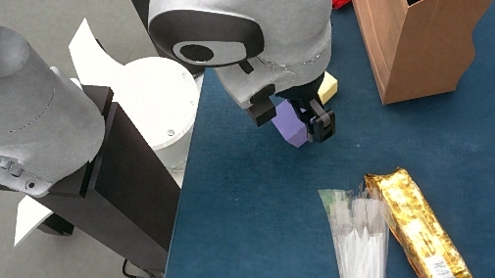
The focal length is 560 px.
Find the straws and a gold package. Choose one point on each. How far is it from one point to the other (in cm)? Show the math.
Straws: pixel (369, 244), depth ≈ 68.0 cm
Gold package: pixel (405, 225), depth ≈ 69.7 cm
Offset across the image ≈ 5.1 cm
Depth offset = 69.7 - 68.0 = 1.7 cm
Straight-line distance = sqrt(offset across the image^2 + depth offset^2) = sqrt(5.1^2 + 1.7^2) = 5.4 cm
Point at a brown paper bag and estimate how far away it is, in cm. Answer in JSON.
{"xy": [407, 55], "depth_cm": 71.5}
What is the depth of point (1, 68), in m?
0.61
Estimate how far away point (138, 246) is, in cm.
116.8
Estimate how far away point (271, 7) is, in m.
0.49
